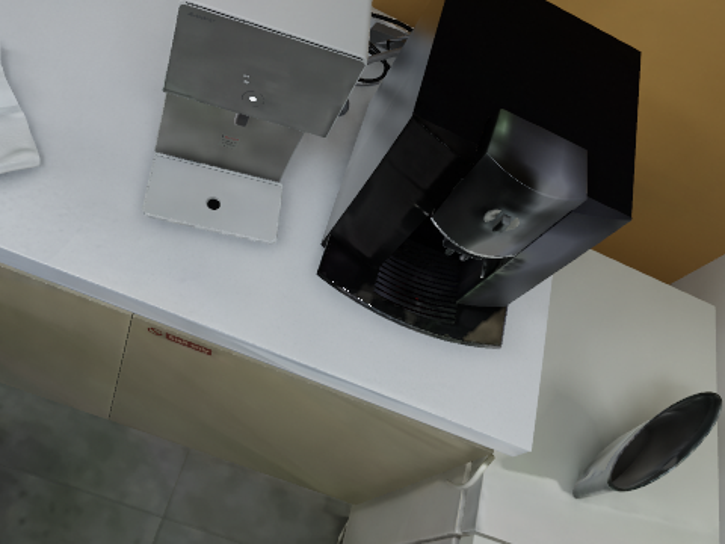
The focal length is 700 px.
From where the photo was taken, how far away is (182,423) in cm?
136.0

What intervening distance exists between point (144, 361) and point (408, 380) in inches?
16.99

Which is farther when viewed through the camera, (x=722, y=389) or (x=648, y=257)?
(x=648, y=257)

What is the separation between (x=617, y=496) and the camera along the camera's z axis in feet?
3.810

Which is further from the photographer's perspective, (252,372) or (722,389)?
(722,389)

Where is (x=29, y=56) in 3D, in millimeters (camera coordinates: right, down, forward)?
(-455, -294, 965)

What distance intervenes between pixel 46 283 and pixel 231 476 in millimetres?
871

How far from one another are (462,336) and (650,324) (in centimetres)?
56.3

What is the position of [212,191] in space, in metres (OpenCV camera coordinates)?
(-0.204, -0.110, 0.954)

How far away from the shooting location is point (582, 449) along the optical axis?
46.28 inches

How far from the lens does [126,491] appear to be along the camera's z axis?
157.0 centimetres

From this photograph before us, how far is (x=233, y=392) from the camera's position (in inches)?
44.39

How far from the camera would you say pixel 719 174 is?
4.262ft

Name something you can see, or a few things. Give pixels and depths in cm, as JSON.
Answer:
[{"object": "grey bin", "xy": [689, 416], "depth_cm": 115.7}, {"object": "black coffee machine", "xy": [452, 136], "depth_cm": 74.6}]

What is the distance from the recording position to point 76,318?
1020 mm

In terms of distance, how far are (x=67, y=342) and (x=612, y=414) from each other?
927 millimetres

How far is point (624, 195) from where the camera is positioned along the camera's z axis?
807 mm

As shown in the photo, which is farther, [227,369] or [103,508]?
[103,508]
